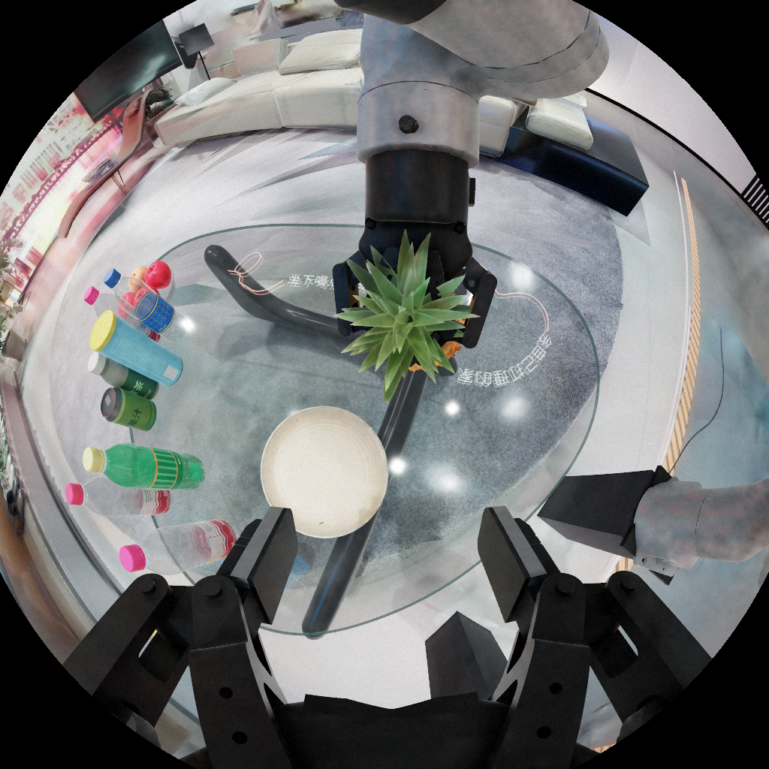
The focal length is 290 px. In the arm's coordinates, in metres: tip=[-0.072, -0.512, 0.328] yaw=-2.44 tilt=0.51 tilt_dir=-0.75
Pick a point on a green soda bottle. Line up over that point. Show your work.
Green soda bottle: at (139, 473)
Where the gripper would land: (401, 487)
Gap right in the picture ≈ -0.329 m
Gap up in the picture ≈ -0.006 m (as if seen from straight overhead; perspective puts the point's pixel above the landing spot)
Picture right, in the arm's axes = (cos(yaw), sin(yaw)) = (cos(-2.44), sin(-2.44)) = (-0.764, -0.645)
Picture up, in the arm's axes = (-sin(yaw), cos(yaw)) = (0.645, -0.764)
Move = gap right × picture right + gap up × picture up = -0.329 × (-0.764, -0.645) + (-0.006) × (0.645, -0.764) = (0.247, 0.217) m
Target = tip + move = (-0.072, -0.512) + (0.247, 0.217) = (0.175, -0.295) m
Distance to move = √(0.247² + 0.217²) = 0.329 m
Lined up before the move (within 0.02 m)? 0.329 ≥ 0.02, so no
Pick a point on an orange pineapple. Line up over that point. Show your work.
Orange pineapple: at (410, 320)
Where the gripper would land: (401, 487)
Gap right in the picture ≈ 0.012 m
Gap up in the picture ≈ 0.122 m
Picture right, in the arm's axes = (cos(yaw), sin(yaw)) = (cos(-2.44), sin(-2.44)) = (-0.764, -0.645)
Picture up, in the arm's axes = (-sin(yaw), cos(yaw)) = (0.645, -0.764)
Move = gap right × picture right + gap up × picture up = 0.012 × (-0.764, -0.645) + 0.122 × (0.645, -0.764) = (0.070, -0.101) m
Target = tip + move = (-0.072, -0.512) + (0.070, -0.101) = (-0.002, -0.613) m
Distance to move = √(0.070² + (-0.101)²) = 0.123 m
Lined up before the move (within 0.02 m)? 0.123 ≥ 0.02, so no
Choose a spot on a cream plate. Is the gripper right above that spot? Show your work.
Cream plate: at (327, 495)
Where the gripper would land: (401, 487)
Gap right in the picture ≈ -0.108 m
Gap up in the picture ≈ -0.013 m
Picture right, in the arm's axes = (cos(yaw), sin(yaw)) = (cos(-2.44), sin(-2.44)) = (-0.764, -0.645)
Picture up, in the arm's axes = (-sin(yaw), cos(yaw)) = (0.645, -0.764)
Move = gap right × picture right + gap up × picture up = -0.108 × (-0.764, -0.645) + (-0.013) × (0.645, -0.764) = (0.074, 0.080) m
Target = tip + move = (-0.072, -0.512) + (0.074, 0.080) = (0.002, -0.432) m
Distance to move = √(0.074² + 0.080²) = 0.109 m
Lined up (within 0.02 m)? 0.109 ≥ 0.02, so no
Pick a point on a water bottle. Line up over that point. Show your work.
Water bottle: at (180, 546)
Where the gripper would land: (401, 487)
Gap right in the picture ≈ -0.257 m
Gap up in the picture ≈ -0.086 m
Picture right, in the arm's axes = (cos(yaw), sin(yaw)) = (cos(-2.44), sin(-2.44)) = (-0.764, -0.645)
Picture up, in the arm's axes = (-sin(yaw), cos(yaw)) = (0.645, -0.764)
Move = gap right × picture right + gap up × picture up = -0.257 × (-0.764, -0.645) + (-0.086) × (0.645, -0.764) = (0.141, 0.231) m
Target = tip + move = (-0.072, -0.512) + (0.141, 0.231) = (0.069, -0.281) m
Distance to move = √(0.141² + 0.231²) = 0.271 m
Lined up before the move (within 0.02 m)? 0.271 ≥ 0.02, so no
